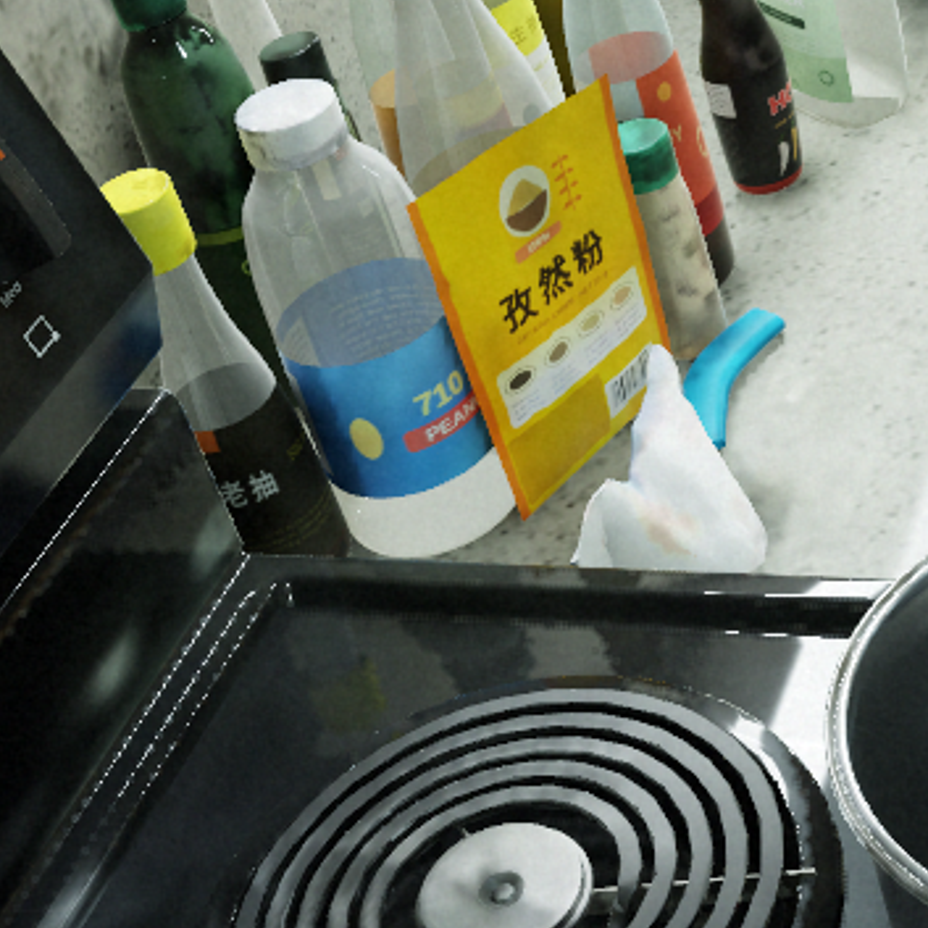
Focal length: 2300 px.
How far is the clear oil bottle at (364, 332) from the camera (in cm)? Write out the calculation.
True size ≈ 22.0 cm
Opposite edges: (281, 81), (437, 554)
Size in the image = sqrt((437 - 281)^2 + (554 - 81)^2) = 498 px
Depth = focal length * true size / size in the image = 2300 * 22.0 / 498 = 101.6 cm
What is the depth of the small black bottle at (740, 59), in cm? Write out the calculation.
True size ≈ 4.4 cm
Opposite edges: (699, 70), (782, 49)
Size in the image = sqrt((782 - 699)^2 + (70 - 49)^2) = 86 px
Depth = focal length * true size / size in the image = 2300 * 4.4 / 86 = 117.7 cm
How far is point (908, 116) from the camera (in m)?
1.238
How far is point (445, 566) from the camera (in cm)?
92.5
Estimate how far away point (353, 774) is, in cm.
83.9
